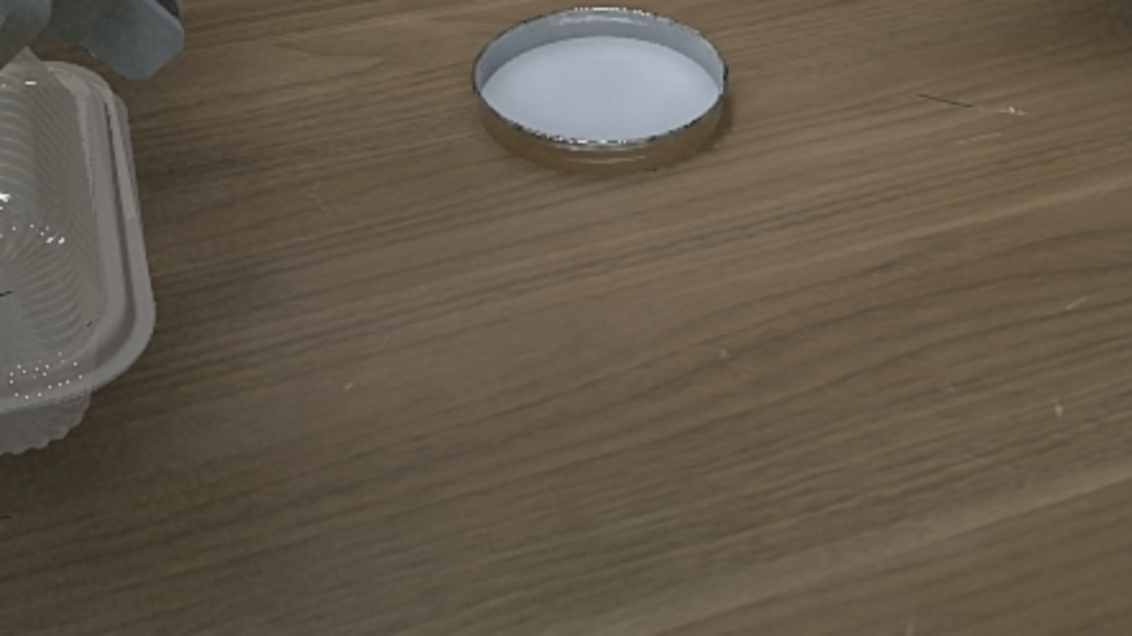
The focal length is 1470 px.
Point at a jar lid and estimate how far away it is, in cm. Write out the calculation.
Location: (594, 108)
Edges: (473, 90), (725, 90)
Size in the image = 725 − 473 = 252 px
True size ≈ 8.7 cm
Depth = focal length × true size / size in the image = 1470 × 8.7 / 252 = 50.7 cm
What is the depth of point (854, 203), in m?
0.47
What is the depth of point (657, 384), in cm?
40.2
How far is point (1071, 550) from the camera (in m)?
0.36
